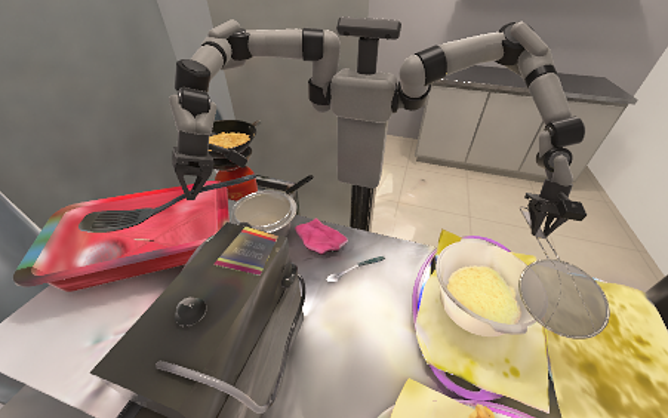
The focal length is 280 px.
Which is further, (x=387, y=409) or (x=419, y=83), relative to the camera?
(x=419, y=83)

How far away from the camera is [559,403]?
23.74 inches

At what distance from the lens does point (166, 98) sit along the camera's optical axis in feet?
5.02

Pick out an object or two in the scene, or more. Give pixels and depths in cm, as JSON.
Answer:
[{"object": "purple tray", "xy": [431, 266], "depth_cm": 89.6}, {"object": "dark grey slotted spatula", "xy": [113, 221], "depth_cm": 55.8}, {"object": "yellow paper sheet", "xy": [418, 415], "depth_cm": 59.9}, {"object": "small mesh strainer", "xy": [576, 317], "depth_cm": 53.7}, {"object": "black wok", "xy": [230, 128], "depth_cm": 149.2}]

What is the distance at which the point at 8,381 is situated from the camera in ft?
3.24

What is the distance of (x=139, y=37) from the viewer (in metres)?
1.33

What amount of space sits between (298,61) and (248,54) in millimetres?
714

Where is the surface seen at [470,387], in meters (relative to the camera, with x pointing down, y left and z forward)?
(0.420, -0.323, 0.654)

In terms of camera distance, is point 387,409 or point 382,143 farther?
point 382,143

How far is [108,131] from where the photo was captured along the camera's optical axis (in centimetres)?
129.3

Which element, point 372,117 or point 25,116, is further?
point 25,116

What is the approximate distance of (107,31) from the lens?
1202mm

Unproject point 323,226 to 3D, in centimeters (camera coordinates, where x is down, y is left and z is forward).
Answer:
(6.2, 3.6, 104.4)

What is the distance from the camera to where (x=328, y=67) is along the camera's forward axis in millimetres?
848

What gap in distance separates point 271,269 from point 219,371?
0.17 meters

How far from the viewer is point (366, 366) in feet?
2.27

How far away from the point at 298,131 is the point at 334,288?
1.12 meters

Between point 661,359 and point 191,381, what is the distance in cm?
105.5
